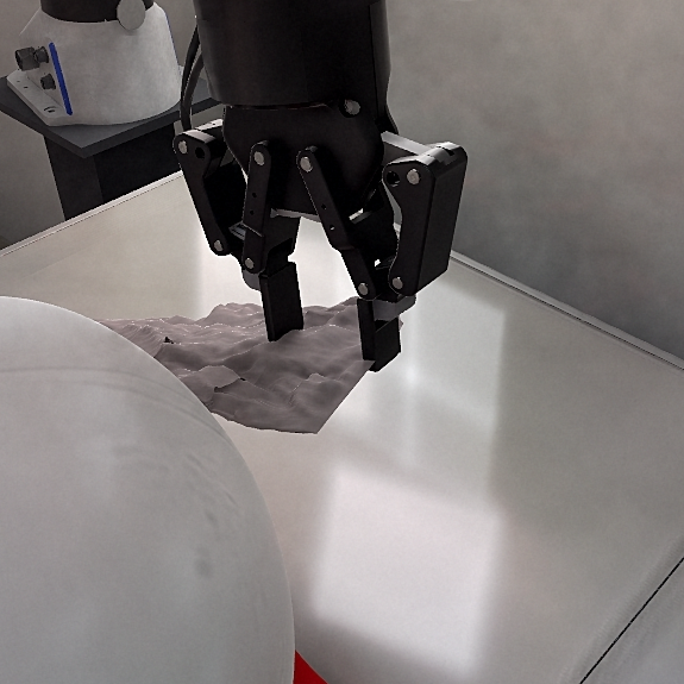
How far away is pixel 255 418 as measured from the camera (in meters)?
0.37

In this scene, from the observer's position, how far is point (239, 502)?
8.90 inches

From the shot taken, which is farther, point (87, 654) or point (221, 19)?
point (221, 19)

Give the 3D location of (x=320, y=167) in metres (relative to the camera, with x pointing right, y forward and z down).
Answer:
(-0.009, 0.351, -0.070)

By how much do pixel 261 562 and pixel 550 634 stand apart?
0.958 feet

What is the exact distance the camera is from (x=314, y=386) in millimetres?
380

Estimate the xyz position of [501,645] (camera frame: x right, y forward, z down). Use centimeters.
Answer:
(8.4, 45.9, 16.1)

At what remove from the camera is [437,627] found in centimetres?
46.9

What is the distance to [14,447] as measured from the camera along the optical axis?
192 mm

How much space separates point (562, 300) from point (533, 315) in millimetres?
306

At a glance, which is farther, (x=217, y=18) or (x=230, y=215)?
(x=230, y=215)

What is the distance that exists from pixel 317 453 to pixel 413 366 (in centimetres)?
10.9

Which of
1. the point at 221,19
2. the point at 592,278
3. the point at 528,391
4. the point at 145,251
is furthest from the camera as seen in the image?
the point at 592,278

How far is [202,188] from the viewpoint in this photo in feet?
1.32

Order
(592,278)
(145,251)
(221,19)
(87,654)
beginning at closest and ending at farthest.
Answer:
(87,654) → (221,19) → (145,251) → (592,278)

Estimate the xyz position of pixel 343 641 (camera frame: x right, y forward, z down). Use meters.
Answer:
(0.001, 0.463, 0.160)

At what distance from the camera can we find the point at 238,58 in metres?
0.32

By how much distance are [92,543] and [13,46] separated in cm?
157.2

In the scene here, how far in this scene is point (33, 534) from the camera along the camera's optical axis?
0.595 feet

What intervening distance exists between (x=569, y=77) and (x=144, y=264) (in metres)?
0.44

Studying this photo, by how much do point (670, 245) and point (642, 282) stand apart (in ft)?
0.18

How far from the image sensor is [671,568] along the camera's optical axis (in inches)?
19.48

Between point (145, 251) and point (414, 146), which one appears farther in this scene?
point (145, 251)
